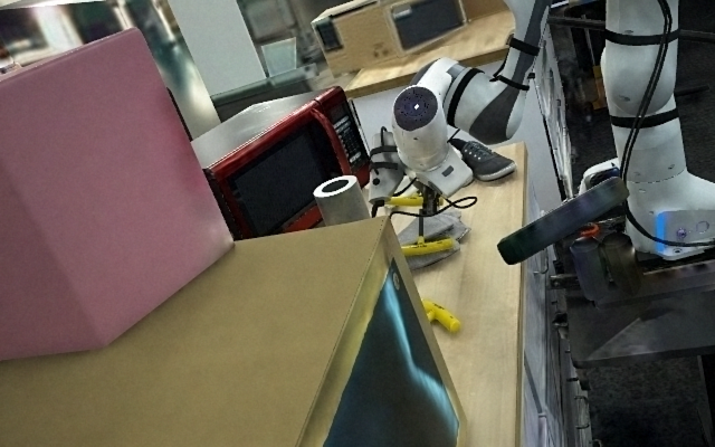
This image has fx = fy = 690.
(1) More than 170 cm between the camera and the spot at (124,49)? True or false?
Solution: False.
(2) Depth of the spot at (55,392) from the viewer, in cm?
Solution: 68.6
(3) For this image, determine the depth of the spot at (607,51). Answer in cm.
Solution: 114.5
(4) Measure the spot at (361,445) to the spot at (55,392), straight line. Answer in cm.
Solution: 31.3
(5) distance from camera to the spot at (505,173), in cm?
Solution: 159.1
(6) Tell me which of the spot at (361,445) and the spot at (488,101) sits nearer to the lens.
Solution: spot at (361,445)
